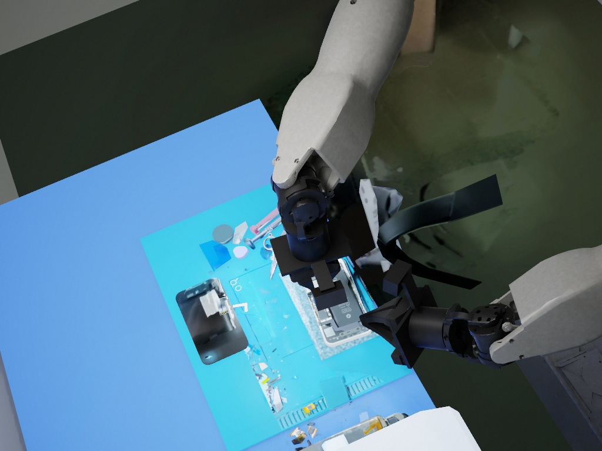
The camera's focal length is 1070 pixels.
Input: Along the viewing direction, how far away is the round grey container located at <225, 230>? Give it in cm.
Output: 171 cm
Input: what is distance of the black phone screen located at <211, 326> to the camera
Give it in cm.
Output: 161 cm
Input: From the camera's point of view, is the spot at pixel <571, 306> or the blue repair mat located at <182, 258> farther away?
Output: the blue repair mat located at <182, 258>
